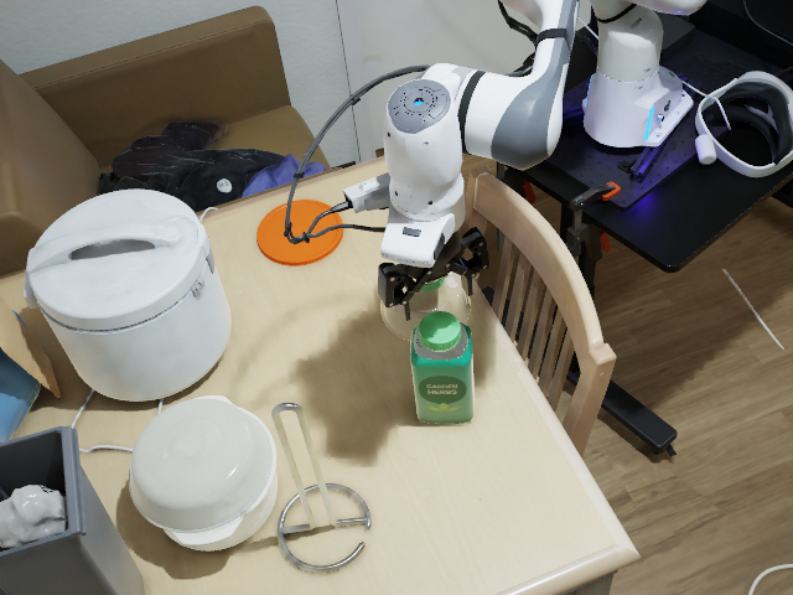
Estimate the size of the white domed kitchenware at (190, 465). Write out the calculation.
Actual span ≈ 19.0 cm
Edges: (130, 465), (271, 465)
Apparent span = 271 - 130 = 141 px
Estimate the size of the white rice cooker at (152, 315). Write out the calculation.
Actual span ≈ 33.0 cm
Edges: (73, 207), (199, 379)
Apparent span = sqrt((199 - 73)^2 + (379 - 207)^2) = 213 px
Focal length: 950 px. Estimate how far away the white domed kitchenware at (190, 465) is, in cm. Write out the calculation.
Distance = focal length * actual span / apparent span = 950 * 19.0 / 141 = 128.0 cm
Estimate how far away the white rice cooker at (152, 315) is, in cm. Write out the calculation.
Distance = focal length * actual span / apparent span = 950 * 33.0 / 213 = 147.2 cm
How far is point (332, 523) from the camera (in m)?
1.348
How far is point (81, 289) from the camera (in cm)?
137.3
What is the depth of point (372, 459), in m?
1.426
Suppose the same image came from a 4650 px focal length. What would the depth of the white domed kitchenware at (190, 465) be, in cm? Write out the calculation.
Distance = focal length * actual span / apparent span = 4650 * 19.0 / 141 = 626.6 cm
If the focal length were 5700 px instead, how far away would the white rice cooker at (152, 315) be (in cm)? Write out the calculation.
Distance = focal length * actual span / apparent span = 5700 * 33.0 / 213 = 883.1 cm
